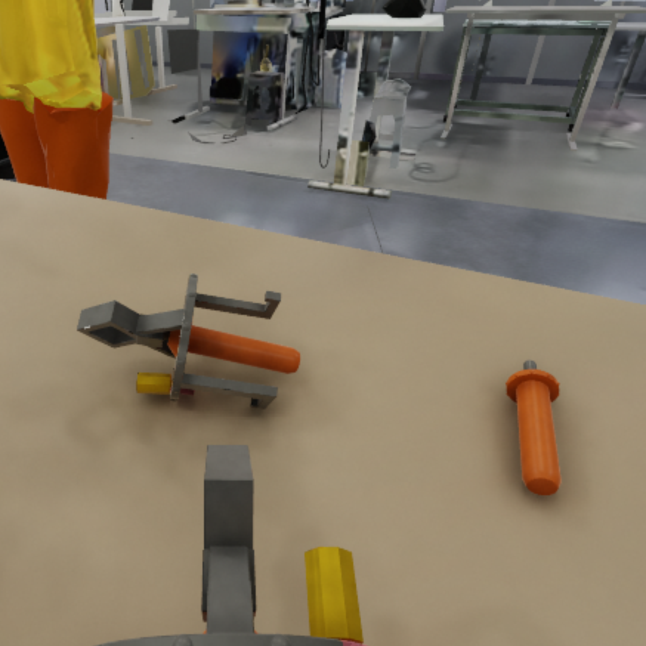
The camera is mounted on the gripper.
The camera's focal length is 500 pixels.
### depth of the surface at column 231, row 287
approx. 35.4 cm

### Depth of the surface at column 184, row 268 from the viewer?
approx. 37.0 cm

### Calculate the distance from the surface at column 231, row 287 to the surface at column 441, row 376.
approx. 15.2 cm

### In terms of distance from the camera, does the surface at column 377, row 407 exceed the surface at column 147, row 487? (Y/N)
Y

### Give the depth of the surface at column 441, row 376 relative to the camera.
approx. 29.7 cm

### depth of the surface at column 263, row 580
approx. 18.1 cm

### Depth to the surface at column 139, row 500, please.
approx. 19.8 cm

